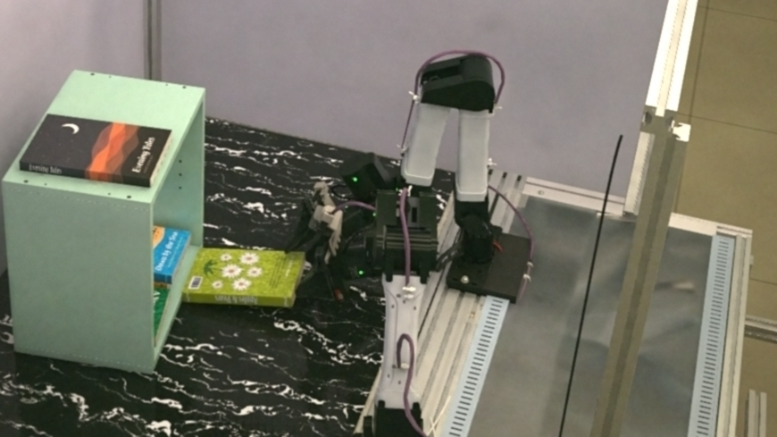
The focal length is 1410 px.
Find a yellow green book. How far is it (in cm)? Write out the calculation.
Location: (273, 270)
Endpoints: (188, 274), (300, 279)
Apparent size = √((300 − 188)² + (279 − 274)²) = 112 px
Actual size ≈ 20.3 cm
Distance from the camera = focal length × actual size / apparent size = 1410 × 20.3 / 112 = 255.6 cm
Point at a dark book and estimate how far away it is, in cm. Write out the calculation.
Location: (122, 153)
Endpoints: (30, 141), (163, 159)
Apparent size = √((163 − 30)² + (159 − 141)²) = 134 px
Actual size ≈ 21.7 cm
Distance from the camera = focal length × actual size / apparent size = 1410 × 21.7 / 134 = 228.3 cm
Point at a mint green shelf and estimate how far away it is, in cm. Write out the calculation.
Location: (73, 302)
Endpoints: (81, 362), (121, 77)
Apparent size = √((121 − 81)² + (362 − 77)²) = 288 px
Actual size ≈ 48.8 cm
Distance from the camera = focal length × actual size / apparent size = 1410 × 48.8 / 288 = 238.9 cm
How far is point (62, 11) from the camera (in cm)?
257.1
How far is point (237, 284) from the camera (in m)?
2.49
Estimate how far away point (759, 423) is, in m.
2.34
